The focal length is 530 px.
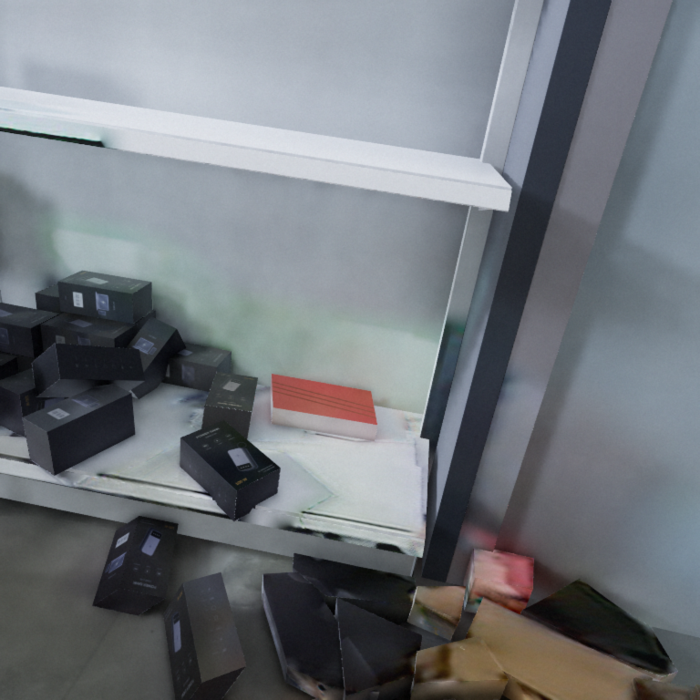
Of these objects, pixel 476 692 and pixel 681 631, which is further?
pixel 681 631

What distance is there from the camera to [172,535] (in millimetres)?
1036

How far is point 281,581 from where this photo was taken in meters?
0.950

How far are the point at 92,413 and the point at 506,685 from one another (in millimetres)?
859

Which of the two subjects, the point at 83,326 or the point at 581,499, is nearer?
the point at 581,499

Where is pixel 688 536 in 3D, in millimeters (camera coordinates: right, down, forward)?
(603, 332, 940)

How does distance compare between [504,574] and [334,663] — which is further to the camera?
[504,574]

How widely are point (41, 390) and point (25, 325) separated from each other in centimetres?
23.4

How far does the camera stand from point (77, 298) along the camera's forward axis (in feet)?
4.043

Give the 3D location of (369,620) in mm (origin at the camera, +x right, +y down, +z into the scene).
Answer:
(33, 457, 893)

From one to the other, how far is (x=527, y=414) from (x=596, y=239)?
30.1cm

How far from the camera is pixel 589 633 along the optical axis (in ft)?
2.953

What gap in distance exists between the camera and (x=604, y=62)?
0.681 m

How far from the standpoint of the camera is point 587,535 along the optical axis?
975mm

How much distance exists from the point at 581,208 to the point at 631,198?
6.9 cm

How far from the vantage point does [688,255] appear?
0.762 metres

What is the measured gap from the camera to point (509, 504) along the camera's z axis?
3.205 ft

